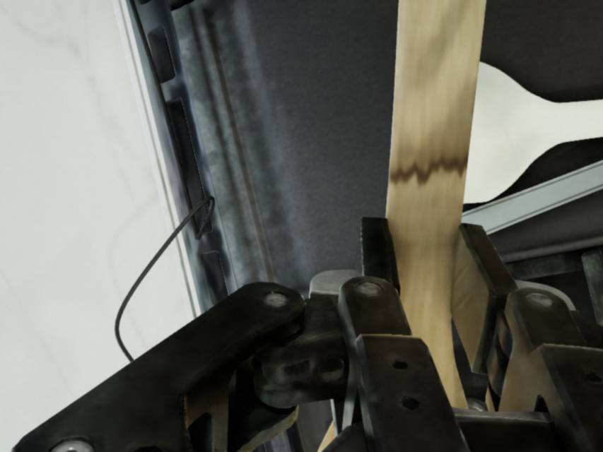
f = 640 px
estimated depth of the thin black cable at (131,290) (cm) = 46.7
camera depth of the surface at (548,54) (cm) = 37.0
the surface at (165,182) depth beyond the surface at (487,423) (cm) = 41.0
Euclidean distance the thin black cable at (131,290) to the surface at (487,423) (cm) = 40.1
